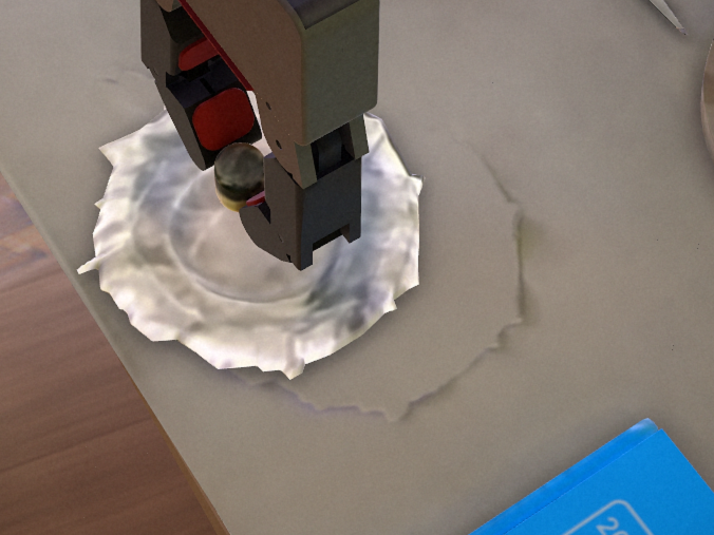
whats closer to the camera the surface at (x=325, y=16) or the surface at (x=181, y=110) the surface at (x=325, y=16)
Quick sanity check: the surface at (x=110, y=274) more than 3 feet out from the camera? yes
how far away is the surface at (x=116, y=158) from the camera in this shot 6.2 feet
Need depth of the surface at (x=654, y=462) from the camera. 5.9 feet
Work out how far the surface at (x=658, y=477) is from the camera's viewpoint. 5.8 feet
